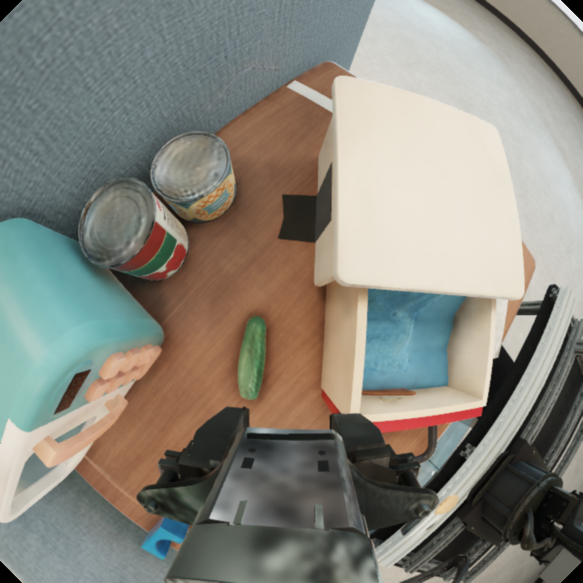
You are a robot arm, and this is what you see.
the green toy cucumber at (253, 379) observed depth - 213 millimeters
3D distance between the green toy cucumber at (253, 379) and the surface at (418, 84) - 1605 millimeters
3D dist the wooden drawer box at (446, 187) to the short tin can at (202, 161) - 176 millimeters
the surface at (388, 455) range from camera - 79 millimeters
